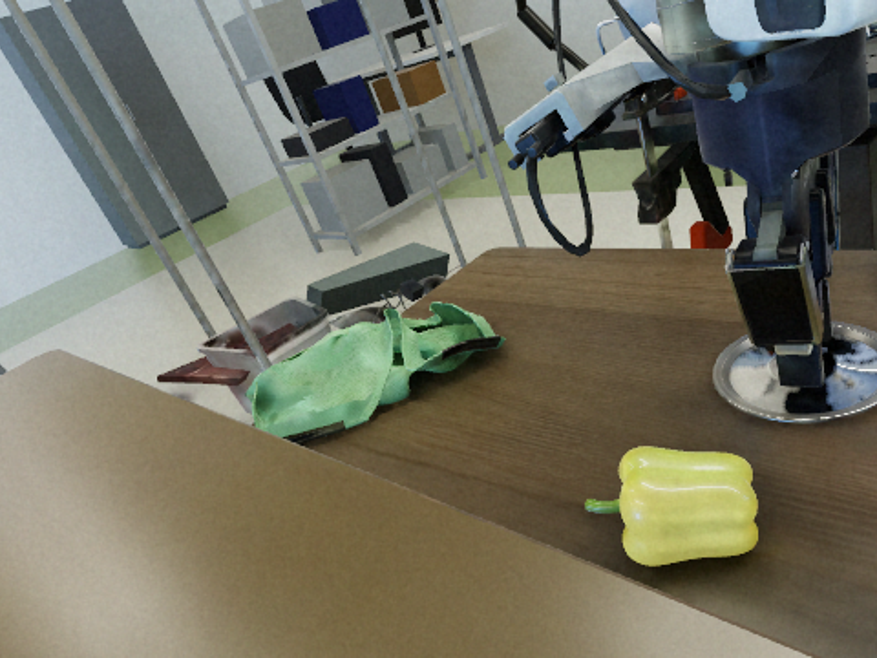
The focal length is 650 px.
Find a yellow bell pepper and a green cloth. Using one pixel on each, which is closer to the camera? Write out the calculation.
Yellow bell pepper: pixel (680, 525), depth ≈ 26.6 cm
Green cloth: pixel (313, 386), depth ≈ 48.0 cm
Compare the depths: 26.6 < 48.0
Answer: yellow bell pepper
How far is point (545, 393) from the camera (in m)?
0.43
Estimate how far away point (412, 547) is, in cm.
15.9
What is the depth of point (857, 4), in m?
0.20
